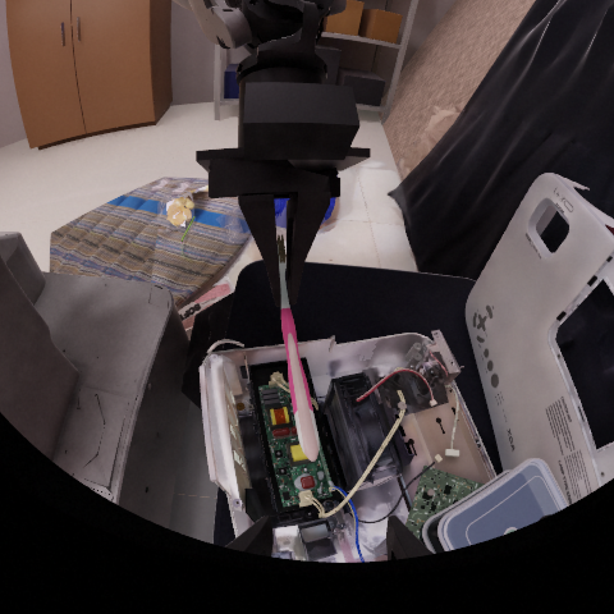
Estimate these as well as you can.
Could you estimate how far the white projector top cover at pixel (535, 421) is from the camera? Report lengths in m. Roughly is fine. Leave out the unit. 0.24
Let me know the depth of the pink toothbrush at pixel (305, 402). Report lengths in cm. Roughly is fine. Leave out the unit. 18
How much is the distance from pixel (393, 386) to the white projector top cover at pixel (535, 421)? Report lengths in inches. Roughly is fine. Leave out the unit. 6
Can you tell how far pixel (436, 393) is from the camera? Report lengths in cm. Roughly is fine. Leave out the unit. 29
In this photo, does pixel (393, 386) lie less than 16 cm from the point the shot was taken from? no
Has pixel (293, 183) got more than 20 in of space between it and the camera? no
